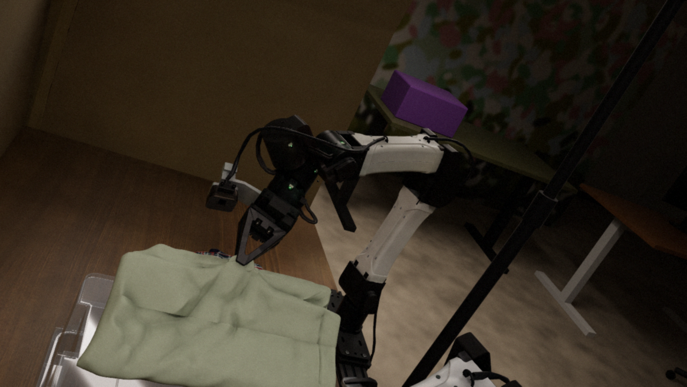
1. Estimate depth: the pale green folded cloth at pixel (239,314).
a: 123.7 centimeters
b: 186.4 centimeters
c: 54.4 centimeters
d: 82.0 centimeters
d
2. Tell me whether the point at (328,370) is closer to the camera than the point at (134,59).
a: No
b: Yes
b
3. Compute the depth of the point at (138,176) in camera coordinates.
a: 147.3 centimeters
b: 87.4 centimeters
a
